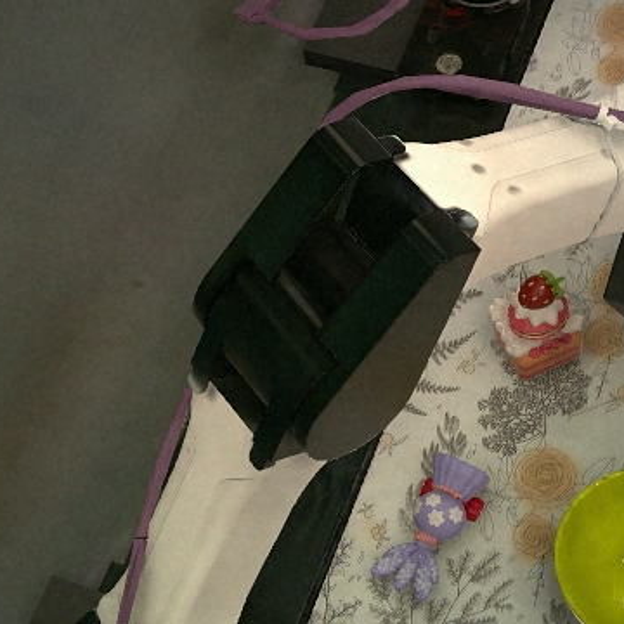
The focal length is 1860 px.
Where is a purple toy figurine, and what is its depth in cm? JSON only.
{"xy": [453, 491], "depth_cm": 114.6}
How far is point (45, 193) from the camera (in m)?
1.334
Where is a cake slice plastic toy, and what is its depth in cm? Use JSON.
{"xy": [550, 338], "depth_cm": 118.5}
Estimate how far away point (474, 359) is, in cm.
122.0
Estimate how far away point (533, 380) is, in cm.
120.7
